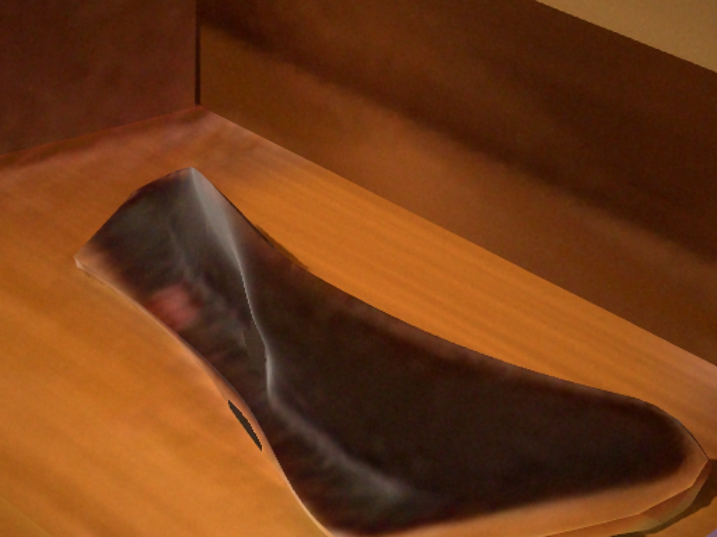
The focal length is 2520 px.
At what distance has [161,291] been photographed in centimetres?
56.3

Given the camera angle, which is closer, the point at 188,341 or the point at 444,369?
the point at 444,369

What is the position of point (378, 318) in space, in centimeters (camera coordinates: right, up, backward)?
(0.4, -0.9, -47.7)

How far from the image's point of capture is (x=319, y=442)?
1.621 feet

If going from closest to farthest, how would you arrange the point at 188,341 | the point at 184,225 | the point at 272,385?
1. the point at 272,385
2. the point at 188,341
3. the point at 184,225

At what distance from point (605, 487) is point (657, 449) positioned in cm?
1.5

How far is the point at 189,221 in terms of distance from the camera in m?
0.58

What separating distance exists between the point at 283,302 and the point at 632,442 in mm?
74

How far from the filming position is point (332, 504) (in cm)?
47.9

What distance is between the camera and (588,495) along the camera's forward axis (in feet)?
1.59

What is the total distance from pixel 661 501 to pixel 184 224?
149 millimetres

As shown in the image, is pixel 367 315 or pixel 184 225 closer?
pixel 367 315

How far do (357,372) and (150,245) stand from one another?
0.12 m

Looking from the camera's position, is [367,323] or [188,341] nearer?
[367,323]

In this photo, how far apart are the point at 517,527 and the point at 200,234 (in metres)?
0.13

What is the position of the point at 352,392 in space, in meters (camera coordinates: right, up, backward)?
(-0.001, -0.024, -0.481)

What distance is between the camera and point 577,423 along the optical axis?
489 mm

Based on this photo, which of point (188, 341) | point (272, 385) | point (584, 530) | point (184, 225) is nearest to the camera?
point (584, 530)

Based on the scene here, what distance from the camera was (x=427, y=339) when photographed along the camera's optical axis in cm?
47.6

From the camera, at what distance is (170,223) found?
0.59m

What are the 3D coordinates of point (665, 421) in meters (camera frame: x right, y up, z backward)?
(0.060, -0.030, -0.495)

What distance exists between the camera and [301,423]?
498mm

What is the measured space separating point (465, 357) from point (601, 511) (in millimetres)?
39
